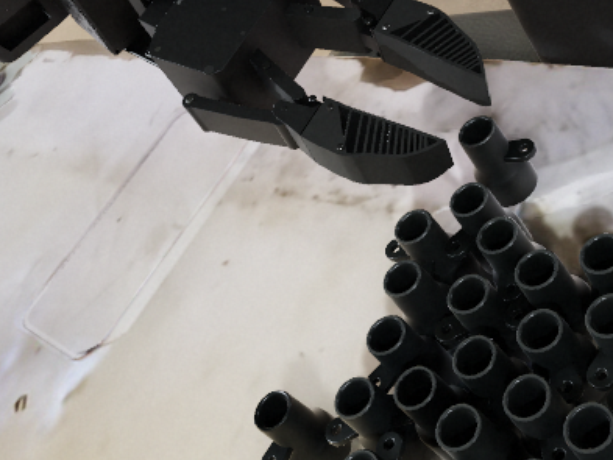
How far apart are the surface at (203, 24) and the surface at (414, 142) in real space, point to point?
0.12 metres
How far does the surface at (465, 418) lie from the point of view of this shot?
0.33 metres
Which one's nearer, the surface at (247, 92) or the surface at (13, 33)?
the surface at (247, 92)
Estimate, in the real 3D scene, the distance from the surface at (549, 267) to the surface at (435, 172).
0.08 metres
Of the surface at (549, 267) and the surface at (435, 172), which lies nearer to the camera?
the surface at (549, 267)
